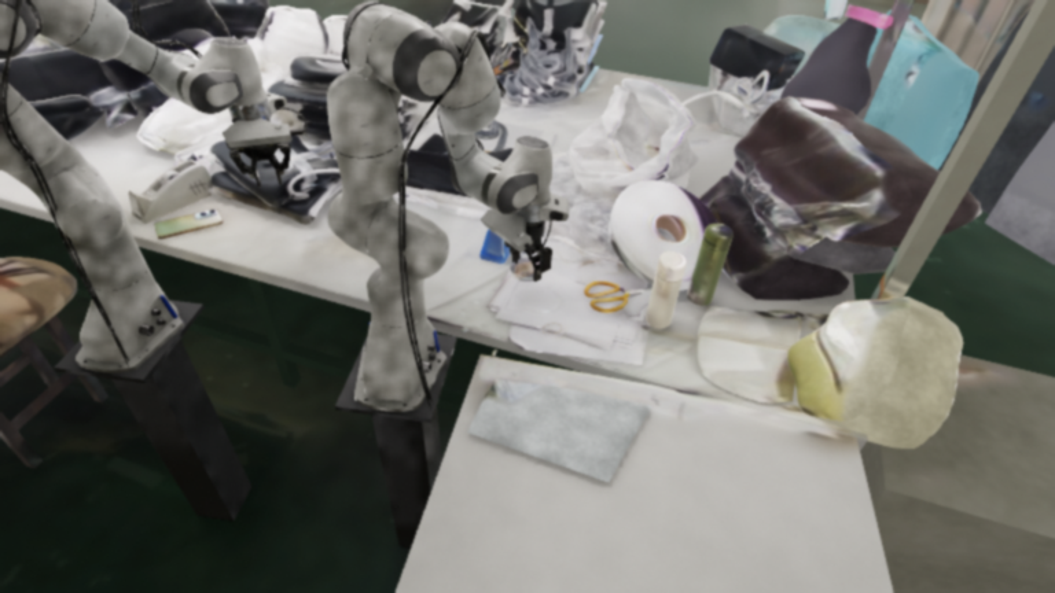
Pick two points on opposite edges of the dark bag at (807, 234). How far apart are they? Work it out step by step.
Real size: about 38.7 cm
Edges: (740, 196), (877, 273)
Apparent size = sqrt((877 - 740)^2 + (273 - 196)^2) = 157 px
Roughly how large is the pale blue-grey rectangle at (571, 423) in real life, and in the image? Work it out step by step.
Real size: about 30.9 cm
Edges: (486, 393), (630, 444)
Apparent size = sqrt((630 - 486)^2 + (444 - 393)^2) = 153 px
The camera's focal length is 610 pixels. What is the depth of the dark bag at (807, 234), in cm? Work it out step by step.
Depth = focal length * real size / apparent size = 610 * 38.7 / 157 = 150.4 cm
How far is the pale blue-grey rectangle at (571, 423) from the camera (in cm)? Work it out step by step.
Depth = focal length * real size / apparent size = 610 * 30.9 / 153 = 123.2 cm
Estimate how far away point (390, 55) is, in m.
0.878
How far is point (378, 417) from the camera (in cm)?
135.6
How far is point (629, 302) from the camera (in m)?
1.496
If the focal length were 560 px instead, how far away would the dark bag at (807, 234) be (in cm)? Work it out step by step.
Depth = focal length * real size / apparent size = 560 * 38.7 / 157 = 138.0 cm
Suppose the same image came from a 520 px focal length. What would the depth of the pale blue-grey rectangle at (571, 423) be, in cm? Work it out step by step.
Depth = focal length * real size / apparent size = 520 * 30.9 / 153 = 105.0 cm
